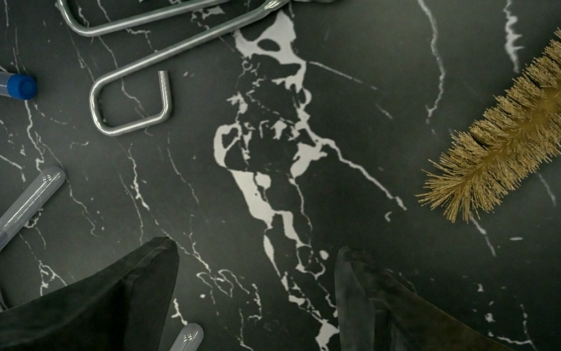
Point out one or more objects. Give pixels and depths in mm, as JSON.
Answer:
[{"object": "blue capped test tube", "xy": [53, 174], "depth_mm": 271}, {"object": "brown test tube brush", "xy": [507, 141], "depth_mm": 180}]

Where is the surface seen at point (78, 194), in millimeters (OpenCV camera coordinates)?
(-109, 10, 281)

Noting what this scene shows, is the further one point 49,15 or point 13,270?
point 13,270

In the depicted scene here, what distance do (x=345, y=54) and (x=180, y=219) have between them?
116 mm

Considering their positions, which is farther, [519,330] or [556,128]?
[519,330]

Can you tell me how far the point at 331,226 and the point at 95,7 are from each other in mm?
151

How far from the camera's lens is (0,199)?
0.304 metres

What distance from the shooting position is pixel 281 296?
0.823 feet

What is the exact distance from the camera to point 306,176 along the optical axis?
230 mm

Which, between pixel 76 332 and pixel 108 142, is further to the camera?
pixel 108 142

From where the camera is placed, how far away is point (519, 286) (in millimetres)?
208

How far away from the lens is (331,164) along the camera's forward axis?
224mm

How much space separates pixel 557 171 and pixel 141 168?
0.185 metres

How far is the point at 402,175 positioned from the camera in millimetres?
214

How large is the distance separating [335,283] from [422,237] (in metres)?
0.082

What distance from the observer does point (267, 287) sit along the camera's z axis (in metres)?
0.252

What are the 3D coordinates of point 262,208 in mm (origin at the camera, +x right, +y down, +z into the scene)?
(-9, 15, 242)

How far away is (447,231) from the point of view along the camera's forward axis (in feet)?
0.699
